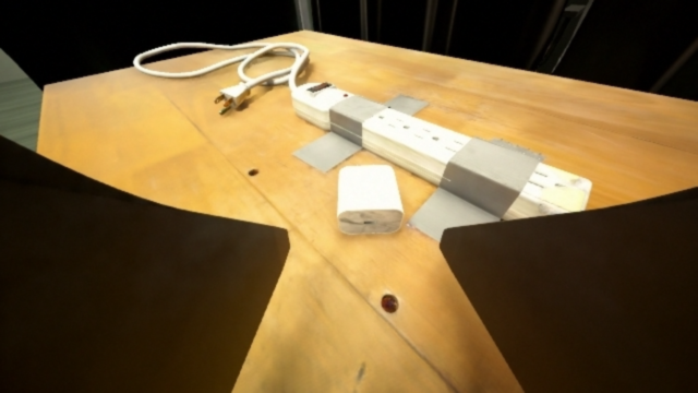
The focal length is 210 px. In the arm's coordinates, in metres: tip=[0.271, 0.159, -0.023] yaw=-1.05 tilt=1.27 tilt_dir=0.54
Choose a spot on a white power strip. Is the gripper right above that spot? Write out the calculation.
White power strip: pixel (424, 159)
Spot straight below the gripper: (363, 269)
Offset right in the picture ≈ 0.052 m
Offset up in the picture ≈ 0.081 m
Picture right, in the arm's axes = (cos(yaw), sin(yaw)) = (cos(-1.05), sin(-1.05)) = (0.498, -0.867)
Picture up, in the arm's axes = (-sin(yaw), cos(yaw)) = (0.867, 0.498)
Move = offset right × picture right + offset up × picture up = 0.052 × (0.498, -0.867) + 0.081 × (0.867, 0.498) = (0.096, -0.005) m
Target = tip + move = (0.271, 0.159) + (0.096, -0.005) = (0.367, 0.154) m
Distance to move = √(0.096² + (-0.005)²) = 0.096 m
Lined up (within 0.02 m)? 0.096 ≥ 0.02, so no
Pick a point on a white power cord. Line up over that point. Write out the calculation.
White power cord: pixel (230, 97)
Spot straight below the gripper: (363, 269)
Offset right in the picture ≈ -0.161 m
Offset up in the picture ≈ 0.219 m
Picture right, in the arm's axes = (cos(yaw), sin(yaw)) = (cos(-1.05), sin(-1.05)) = (0.498, -0.867)
Picture up, in the arm's axes = (-sin(yaw), cos(yaw)) = (0.867, 0.498)
Move = offset right × picture right + offset up × picture up = -0.161 × (0.498, -0.867) + 0.219 × (0.867, 0.498) = (0.110, 0.249) m
Target = tip + move = (0.271, 0.159) + (0.110, 0.249) = (0.381, 0.408) m
Distance to move = √(0.110² + 0.249²) = 0.272 m
Already lined up (within 0.02 m)? 0.272 ≥ 0.02, so no
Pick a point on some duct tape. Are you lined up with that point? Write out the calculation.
Duct tape: pixel (473, 176)
Spot straight below the gripper: (363, 269)
Offset right in the picture ≈ 0.078 m
Offset up in the picture ≈ 0.054 m
Picture right, in the arm's axes = (cos(yaw), sin(yaw)) = (cos(-1.05), sin(-1.05)) = (0.498, -0.867)
Picture up, in the arm's axes = (-sin(yaw), cos(yaw)) = (0.867, 0.498)
Move = offset right × picture right + offset up × picture up = 0.078 × (0.498, -0.867) + 0.054 × (0.867, 0.498) = (0.086, -0.041) m
Target = tip + move = (0.271, 0.159) + (0.086, -0.041) = (0.357, 0.118) m
Distance to move = √(0.086² + (-0.041)²) = 0.095 m
Lined up (within 0.02 m)? 0.095 ≥ 0.02, so no
